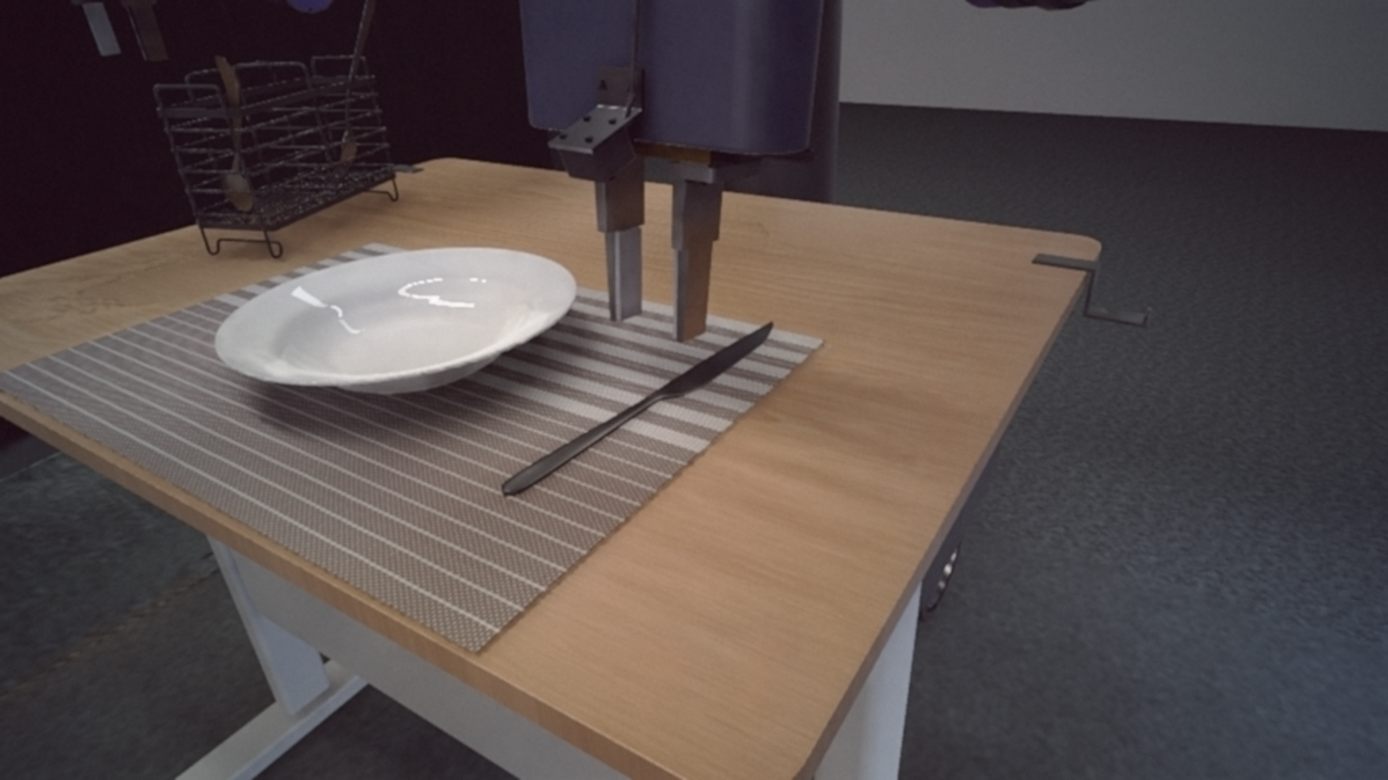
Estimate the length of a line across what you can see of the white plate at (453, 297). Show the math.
True span ≈ 20.3 cm
Opposite edges: (215, 349), (576, 297)
Apparent span = √((576 - 215)² + (349 - 297)²) = 365 px
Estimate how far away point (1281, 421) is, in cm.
154.5
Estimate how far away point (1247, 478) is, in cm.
139.0
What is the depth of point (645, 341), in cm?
51.4
